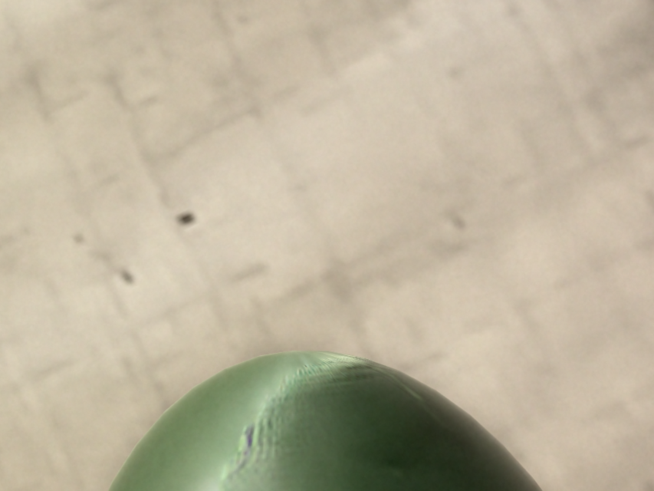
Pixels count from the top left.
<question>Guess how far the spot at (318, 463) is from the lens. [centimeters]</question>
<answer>9</answer>
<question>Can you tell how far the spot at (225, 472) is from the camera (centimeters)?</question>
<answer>9</answer>
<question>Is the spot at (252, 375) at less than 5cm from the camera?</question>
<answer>No.</answer>
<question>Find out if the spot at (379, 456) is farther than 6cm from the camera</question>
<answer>Yes.</answer>
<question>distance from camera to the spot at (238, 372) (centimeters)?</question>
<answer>10</answer>
